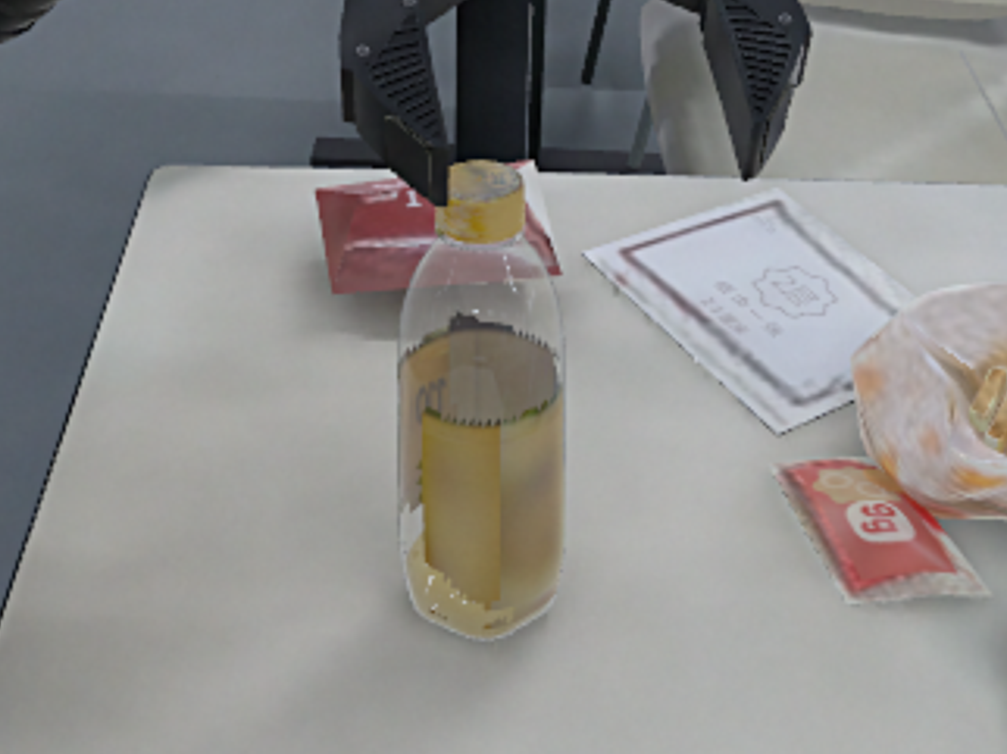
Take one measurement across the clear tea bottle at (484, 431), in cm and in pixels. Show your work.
Actual span: about 6.1 cm
Endpoints: (397, 431), (565, 431)
Span in the image = 565 - 397 = 168 px
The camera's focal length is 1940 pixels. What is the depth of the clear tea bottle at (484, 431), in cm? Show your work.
Depth = focal length * actual span / span in the image = 1940 * 6.1 / 168 = 70.4 cm
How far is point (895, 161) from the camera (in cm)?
171.3
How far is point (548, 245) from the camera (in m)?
0.920
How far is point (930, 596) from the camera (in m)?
0.758
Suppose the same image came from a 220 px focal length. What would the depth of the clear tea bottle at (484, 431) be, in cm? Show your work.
Depth = focal length * actual span / span in the image = 220 * 6.1 / 168 = 8.0 cm
